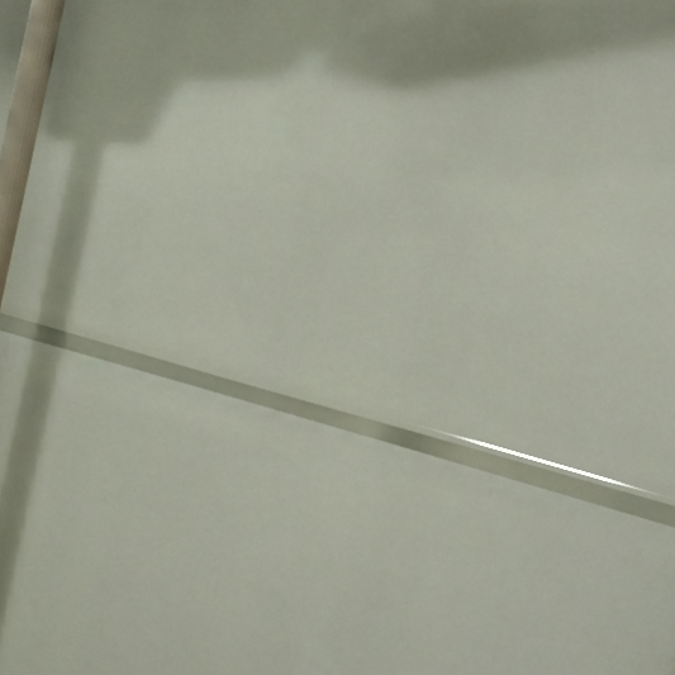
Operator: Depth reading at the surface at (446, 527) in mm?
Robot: Roughly 506 mm.
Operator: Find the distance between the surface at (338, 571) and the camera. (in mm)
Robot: The surface at (338, 571) sits about 503 mm away.
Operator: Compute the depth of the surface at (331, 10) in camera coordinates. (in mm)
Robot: About 548 mm from the camera.
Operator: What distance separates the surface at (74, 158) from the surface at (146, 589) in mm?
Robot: About 59 mm apart.
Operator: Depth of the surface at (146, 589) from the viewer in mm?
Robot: 501 mm.
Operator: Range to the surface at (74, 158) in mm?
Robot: Depth: 535 mm.
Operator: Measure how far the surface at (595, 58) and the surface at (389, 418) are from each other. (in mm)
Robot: About 56 mm, straight-line.
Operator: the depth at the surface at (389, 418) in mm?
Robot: It's about 514 mm away.
